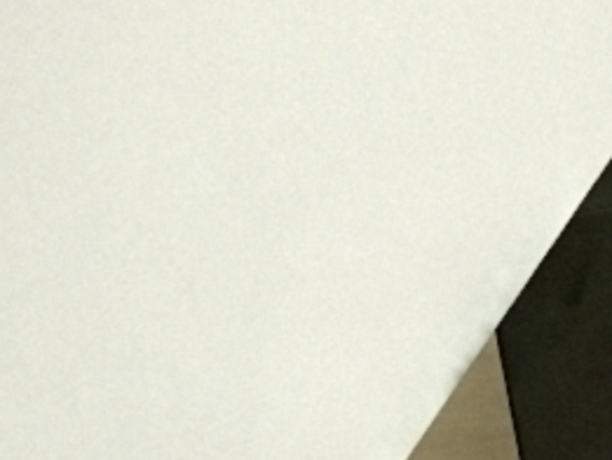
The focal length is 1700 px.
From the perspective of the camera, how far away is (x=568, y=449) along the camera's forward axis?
766mm

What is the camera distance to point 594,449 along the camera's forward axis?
766 mm

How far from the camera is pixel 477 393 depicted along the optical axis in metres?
1.269

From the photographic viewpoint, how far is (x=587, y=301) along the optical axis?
72.1 cm

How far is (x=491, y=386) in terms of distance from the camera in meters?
1.272
